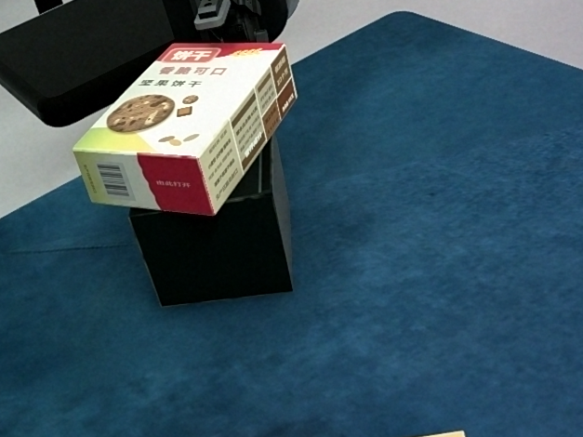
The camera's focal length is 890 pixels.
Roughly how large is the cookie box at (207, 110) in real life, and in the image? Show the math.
True size: about 16.6 cm
Opposite edges: (120, 205), (272, 42)
Size in the image = sqrt((272 - 120)^2 + (205 - 42)^2) = 223 px
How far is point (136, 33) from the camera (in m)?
1.714
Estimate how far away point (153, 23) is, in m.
1.733
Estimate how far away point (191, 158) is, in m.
0.558
